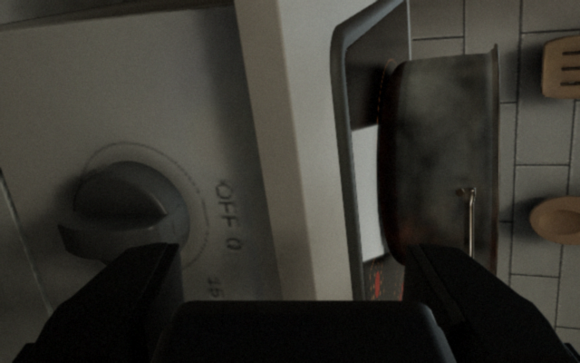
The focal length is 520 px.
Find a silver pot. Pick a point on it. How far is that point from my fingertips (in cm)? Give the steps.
Where the fingertips would meet: pixel (293, 282), depth ≈ 12.4 cm
Silver pot: pixel (455, 147), depth ≈ 22.4 cm
Forward = object depth - fingertip depth = 22.4 - 12.4 = 10.0 cm
Right of the fingertips ≈ 7.0 cm
Down from the fingertips ≈ -3.9 cm
Distance = sqrt(forward^2 + right^2 + down^2) = sqrt(10.0^2 + 7.0^2 + (-3.9)^2) = 12.8 cm
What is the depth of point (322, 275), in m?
0.171
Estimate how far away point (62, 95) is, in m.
0.179
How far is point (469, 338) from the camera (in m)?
0.085
